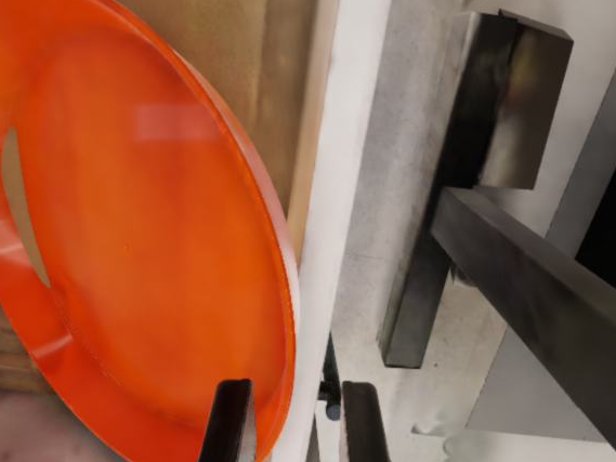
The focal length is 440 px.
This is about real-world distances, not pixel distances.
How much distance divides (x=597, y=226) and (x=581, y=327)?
1.628ft

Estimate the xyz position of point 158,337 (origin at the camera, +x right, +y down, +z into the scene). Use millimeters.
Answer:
(-61, 43, 181)

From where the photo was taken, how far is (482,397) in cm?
90.2

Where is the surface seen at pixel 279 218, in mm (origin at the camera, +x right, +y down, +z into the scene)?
(-8, -4, 118)

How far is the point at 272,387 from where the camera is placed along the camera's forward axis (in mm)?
151

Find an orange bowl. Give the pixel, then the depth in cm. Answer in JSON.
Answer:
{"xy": [162, 197], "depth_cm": 15.1}

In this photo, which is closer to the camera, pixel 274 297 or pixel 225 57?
pixel 274 297

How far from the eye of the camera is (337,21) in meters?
0.11

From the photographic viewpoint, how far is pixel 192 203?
14.4cm

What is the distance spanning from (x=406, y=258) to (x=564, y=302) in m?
0.34

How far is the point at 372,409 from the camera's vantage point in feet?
0.29

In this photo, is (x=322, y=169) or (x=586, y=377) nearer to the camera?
(x=322, y=169)

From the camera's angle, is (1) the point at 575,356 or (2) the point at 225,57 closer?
(2) the point at 225,57

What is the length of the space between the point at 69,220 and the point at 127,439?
3.93 inches

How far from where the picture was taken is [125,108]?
14.8 centimetres

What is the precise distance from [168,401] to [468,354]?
0.79 metres

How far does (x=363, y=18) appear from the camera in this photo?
107mm

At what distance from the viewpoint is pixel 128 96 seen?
145mm
